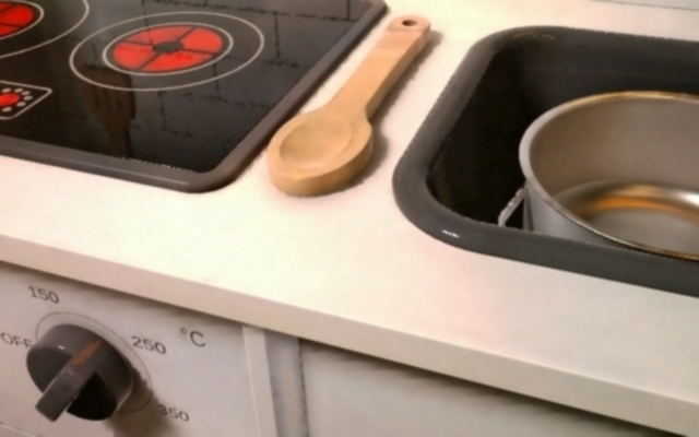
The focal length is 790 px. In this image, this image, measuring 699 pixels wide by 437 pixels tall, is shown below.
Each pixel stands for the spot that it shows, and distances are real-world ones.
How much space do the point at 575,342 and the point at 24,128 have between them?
22.6 centimetres

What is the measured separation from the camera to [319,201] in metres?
0.273

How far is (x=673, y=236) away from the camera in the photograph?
1.137 ft

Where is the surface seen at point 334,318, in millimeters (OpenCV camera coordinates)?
(-4, 29, 227)

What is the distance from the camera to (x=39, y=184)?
0.943 feet

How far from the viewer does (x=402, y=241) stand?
25.3 cm

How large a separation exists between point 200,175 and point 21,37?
0.560 ft

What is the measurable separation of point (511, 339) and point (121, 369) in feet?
0.493

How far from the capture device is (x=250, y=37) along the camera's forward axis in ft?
1.250

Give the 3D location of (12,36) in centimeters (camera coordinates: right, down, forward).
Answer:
(-16.7, -9.0, 39.1)

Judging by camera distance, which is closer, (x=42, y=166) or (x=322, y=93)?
(x=42, y=166)

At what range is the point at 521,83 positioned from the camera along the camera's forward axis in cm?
37.9

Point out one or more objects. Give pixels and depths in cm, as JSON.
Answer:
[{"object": "oven knob", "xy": [92, 378], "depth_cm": 28.5}, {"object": "wooden spoon", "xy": [303, 142], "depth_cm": 29.4}]

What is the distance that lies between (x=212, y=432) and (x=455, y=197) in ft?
0.426

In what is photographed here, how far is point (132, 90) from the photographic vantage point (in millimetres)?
338

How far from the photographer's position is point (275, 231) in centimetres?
25.9

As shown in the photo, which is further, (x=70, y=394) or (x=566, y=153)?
(x=566, y=153)

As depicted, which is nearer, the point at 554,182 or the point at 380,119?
the point at 380,119
